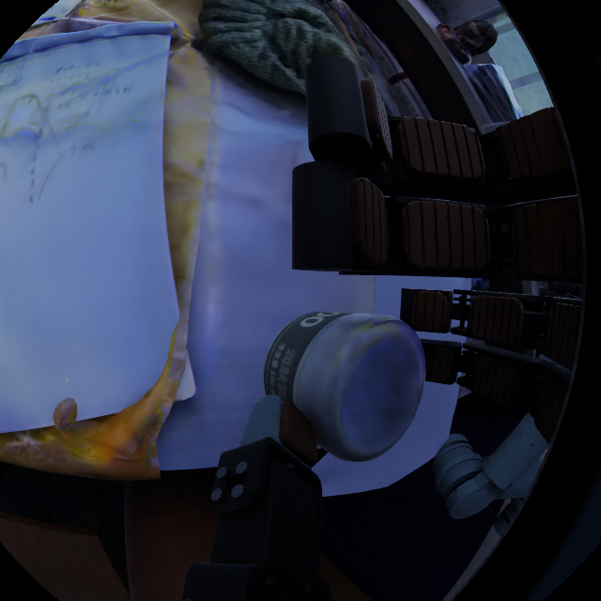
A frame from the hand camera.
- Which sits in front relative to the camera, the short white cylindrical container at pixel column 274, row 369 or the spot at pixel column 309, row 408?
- The spot at pixel column 309, row 408.
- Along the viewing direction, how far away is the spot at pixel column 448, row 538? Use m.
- 0.444 m.
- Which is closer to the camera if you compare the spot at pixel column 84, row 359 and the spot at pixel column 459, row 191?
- The spot at pixel column 459, row 191.
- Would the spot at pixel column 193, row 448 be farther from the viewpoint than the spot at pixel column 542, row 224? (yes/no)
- Yes.
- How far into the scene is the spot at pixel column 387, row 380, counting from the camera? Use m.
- 0.095 m.
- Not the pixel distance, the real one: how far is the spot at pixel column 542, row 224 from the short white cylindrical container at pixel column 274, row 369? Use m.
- 0.110 m.
